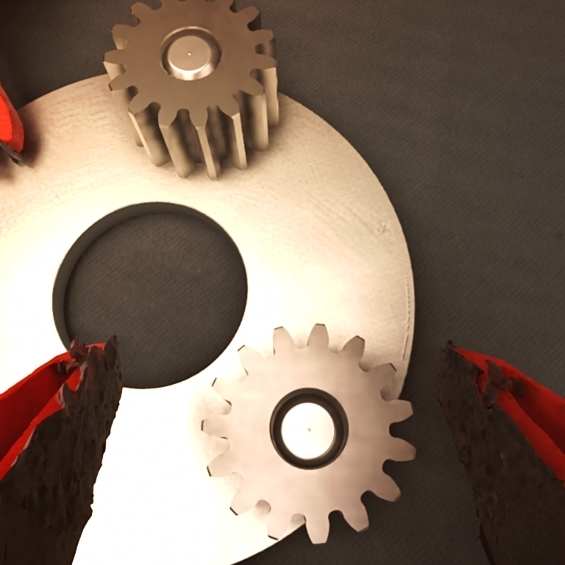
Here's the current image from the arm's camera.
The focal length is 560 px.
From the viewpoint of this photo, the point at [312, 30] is 17.8 cm away.
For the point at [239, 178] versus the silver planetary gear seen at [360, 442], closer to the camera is the silver planetary gear seen at [360, 442].
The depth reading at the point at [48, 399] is 8.2 cm.
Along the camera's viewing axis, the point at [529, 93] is 17.0 cm out.
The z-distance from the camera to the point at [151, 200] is 15.2 cm.
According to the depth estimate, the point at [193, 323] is 15.0 cm from the camera.
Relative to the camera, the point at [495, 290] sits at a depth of 15.2 cm.
